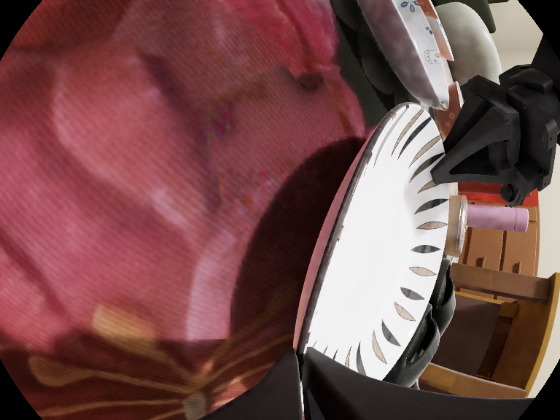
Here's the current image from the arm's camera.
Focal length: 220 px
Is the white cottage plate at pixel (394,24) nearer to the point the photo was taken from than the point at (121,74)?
no
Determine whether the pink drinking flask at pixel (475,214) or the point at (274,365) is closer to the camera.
the point at (274,365)
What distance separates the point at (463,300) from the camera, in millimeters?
489 millimeters
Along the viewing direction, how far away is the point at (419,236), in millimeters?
168 millimeters
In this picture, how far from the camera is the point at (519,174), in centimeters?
9.4 centimeters
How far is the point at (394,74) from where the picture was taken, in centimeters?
15.5 centimeters
